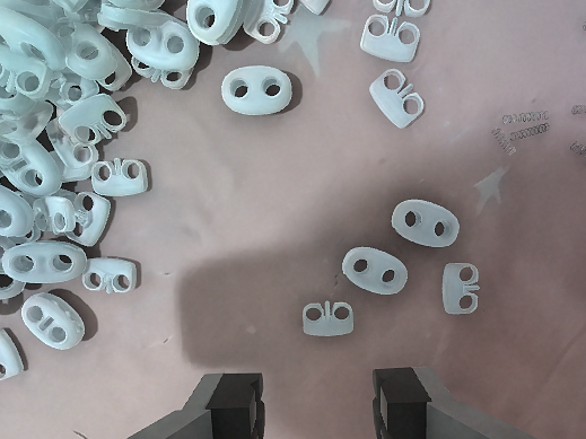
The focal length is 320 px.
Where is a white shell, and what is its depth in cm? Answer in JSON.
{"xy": [374, 262], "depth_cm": 10.4}
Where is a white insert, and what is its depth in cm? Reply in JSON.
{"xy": [332, 324], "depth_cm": 11.2}
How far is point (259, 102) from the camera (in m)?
0.10
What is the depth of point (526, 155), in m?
0.11
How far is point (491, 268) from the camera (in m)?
0.11
